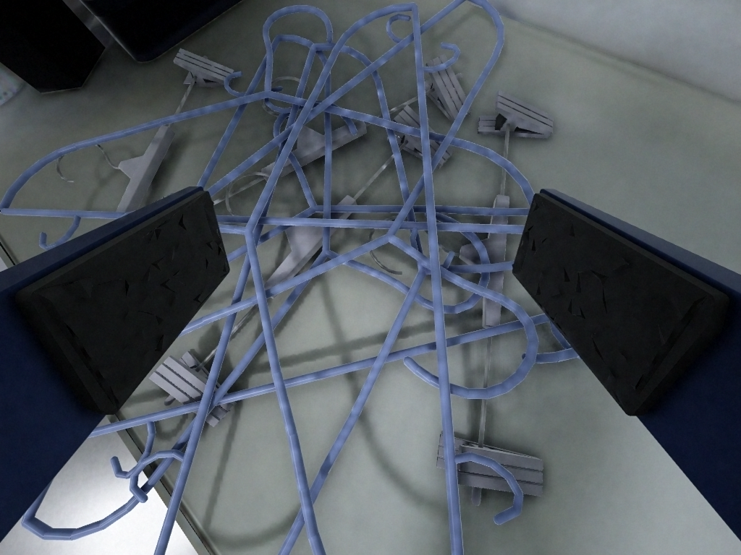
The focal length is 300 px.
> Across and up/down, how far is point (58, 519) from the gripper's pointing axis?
The sideways and vertical offset from the gripper's axis to point (58, 519) is 28.9 cm left and 30.1 cm down.
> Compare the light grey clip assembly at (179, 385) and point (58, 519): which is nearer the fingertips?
The answer is the light grey clip assembly at (179, 385).
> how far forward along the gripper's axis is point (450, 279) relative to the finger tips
Still 7.0 cm.
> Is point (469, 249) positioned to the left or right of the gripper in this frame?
Right, judging by the image.
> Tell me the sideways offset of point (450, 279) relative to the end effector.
Approximately 4.7 cm right.
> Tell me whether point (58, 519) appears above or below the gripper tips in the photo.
In the photo, point (58, 519) is below the gripper tips.
